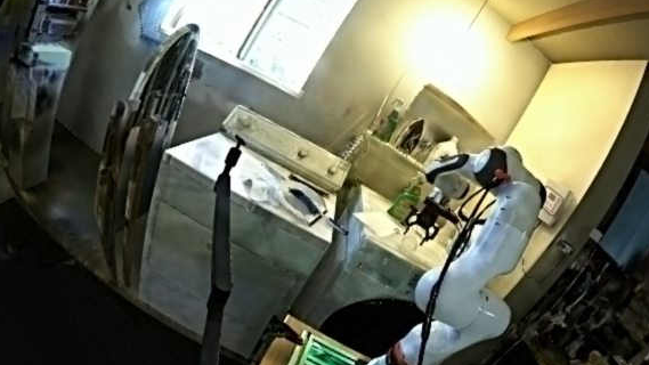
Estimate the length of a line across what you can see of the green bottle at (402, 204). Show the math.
Physical size ≈ 20.2 cm
Endpoints: (391, 216), (419, 188)
Apparent size = sqrt((419 - 391)^2 + (216 - 188)^2) = 40 px
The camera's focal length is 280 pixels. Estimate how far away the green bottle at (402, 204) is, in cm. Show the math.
Depth = focal length * physical size / apparent size = 280 * 20.2 / 40 = 141.4 cm
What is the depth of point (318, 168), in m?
1.455
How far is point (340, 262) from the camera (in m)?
1.131
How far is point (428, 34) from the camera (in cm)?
155.3
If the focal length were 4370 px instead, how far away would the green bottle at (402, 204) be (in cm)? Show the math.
Depth = focal length * physical size / apparent size = 4370 * 20.2 / 40 = 2206.8 cm
